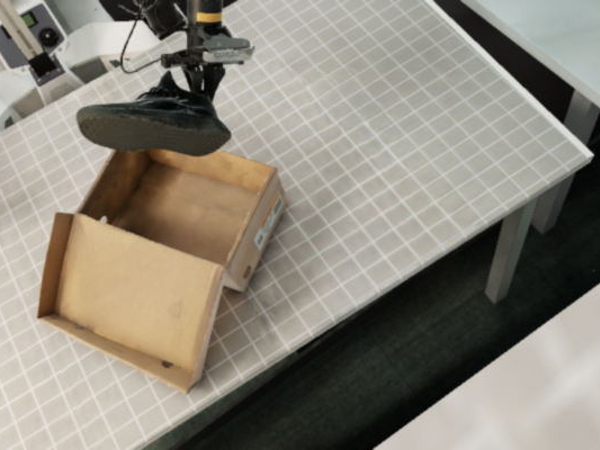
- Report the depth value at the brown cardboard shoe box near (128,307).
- 4.0 feet.
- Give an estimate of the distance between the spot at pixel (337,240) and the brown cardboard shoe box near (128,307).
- 1.3 feet.
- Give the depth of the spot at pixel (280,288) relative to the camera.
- 4.1 feet.
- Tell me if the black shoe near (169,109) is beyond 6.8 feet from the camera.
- No.
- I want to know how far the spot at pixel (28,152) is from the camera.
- 4.9 feet.
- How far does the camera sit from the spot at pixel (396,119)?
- 4.6 feet.
